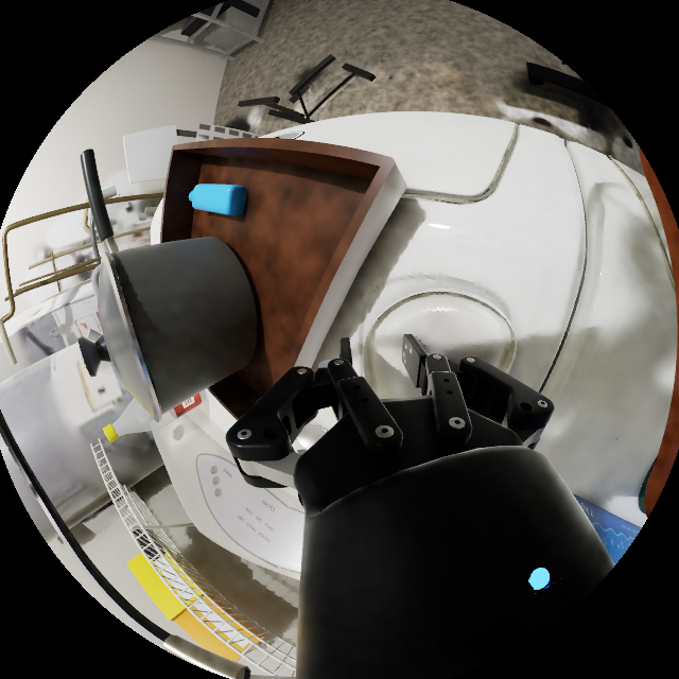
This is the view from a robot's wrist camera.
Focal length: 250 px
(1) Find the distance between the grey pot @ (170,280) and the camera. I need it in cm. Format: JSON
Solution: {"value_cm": 17.1}
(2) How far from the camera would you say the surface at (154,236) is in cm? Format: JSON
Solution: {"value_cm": 37.5}
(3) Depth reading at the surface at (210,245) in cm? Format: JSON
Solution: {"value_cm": 22.3}
